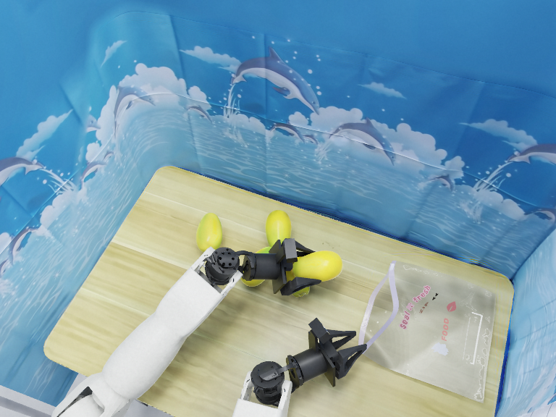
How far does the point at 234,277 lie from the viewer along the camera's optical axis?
3.251 feet

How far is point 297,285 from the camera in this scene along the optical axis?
3.300 ft

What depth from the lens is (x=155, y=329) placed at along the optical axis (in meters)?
0.95

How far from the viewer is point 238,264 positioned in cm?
99.1

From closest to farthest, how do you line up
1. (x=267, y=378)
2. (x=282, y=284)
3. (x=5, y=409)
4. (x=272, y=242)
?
(x=267, y=378) → (x=282, y=284) → (x=272, y=242) → (x=5, y=409)

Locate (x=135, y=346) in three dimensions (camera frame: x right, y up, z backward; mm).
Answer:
(-282, -273, -949)

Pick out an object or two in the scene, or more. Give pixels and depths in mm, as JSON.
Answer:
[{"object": "yellow papaya", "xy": [323, 260], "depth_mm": 1045}, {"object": "clear zipper bag", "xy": [445, 341], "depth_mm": 1119}]

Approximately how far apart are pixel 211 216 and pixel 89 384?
1.588ft

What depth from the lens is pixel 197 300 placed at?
96.0 centimetres

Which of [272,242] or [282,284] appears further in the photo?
[272,242]

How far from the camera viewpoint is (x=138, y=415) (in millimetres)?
1738

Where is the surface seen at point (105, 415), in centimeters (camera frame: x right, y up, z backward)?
(-33.7, -40.5, -93.6)

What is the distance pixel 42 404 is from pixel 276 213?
1235 millimetres

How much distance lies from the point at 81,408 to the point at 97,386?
5.2 cm

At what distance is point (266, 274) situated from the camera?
39.94 inches

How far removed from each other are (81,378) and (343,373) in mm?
1239

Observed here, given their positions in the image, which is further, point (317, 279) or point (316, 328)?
point (317, 279)

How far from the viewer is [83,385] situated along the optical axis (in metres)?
0.97
